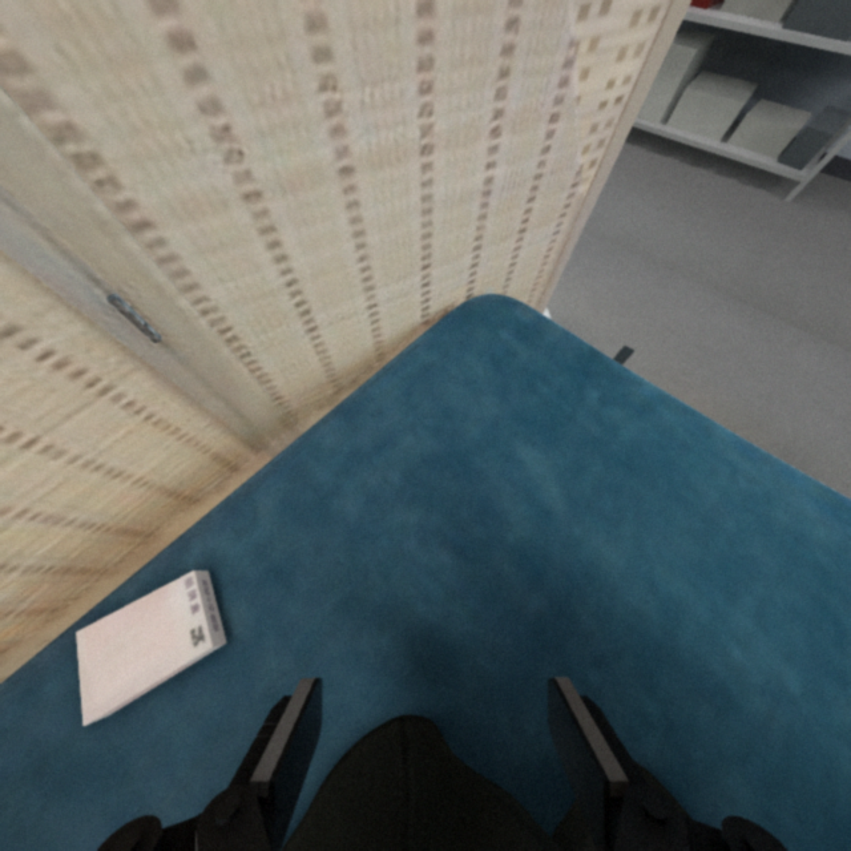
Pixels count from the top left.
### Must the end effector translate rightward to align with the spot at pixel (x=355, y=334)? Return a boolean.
false

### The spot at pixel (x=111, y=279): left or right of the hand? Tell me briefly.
Looks like left.

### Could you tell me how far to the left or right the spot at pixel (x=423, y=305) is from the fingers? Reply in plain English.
6 mm to the left to line up with the spot at pixel (x=423, y=305).

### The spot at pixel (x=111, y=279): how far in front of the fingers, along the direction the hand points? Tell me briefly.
The spot at pixel (x=111, y=279): 68 mm.

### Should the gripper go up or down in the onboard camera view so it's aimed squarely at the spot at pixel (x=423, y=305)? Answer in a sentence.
It's up.

